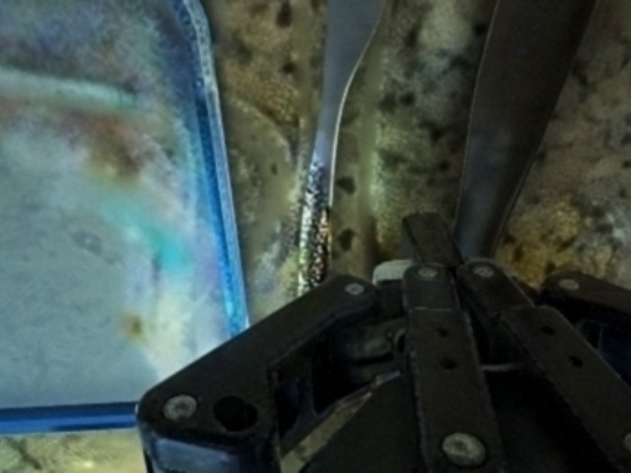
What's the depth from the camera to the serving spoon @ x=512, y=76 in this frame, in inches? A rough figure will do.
6 in
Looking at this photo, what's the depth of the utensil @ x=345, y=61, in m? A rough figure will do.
0.16 m
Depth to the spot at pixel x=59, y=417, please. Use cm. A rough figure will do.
21 cm
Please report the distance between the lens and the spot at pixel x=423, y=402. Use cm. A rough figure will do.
8 cm
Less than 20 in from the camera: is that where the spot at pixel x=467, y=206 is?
yes
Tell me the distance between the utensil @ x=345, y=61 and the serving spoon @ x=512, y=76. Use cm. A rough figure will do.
5 cm
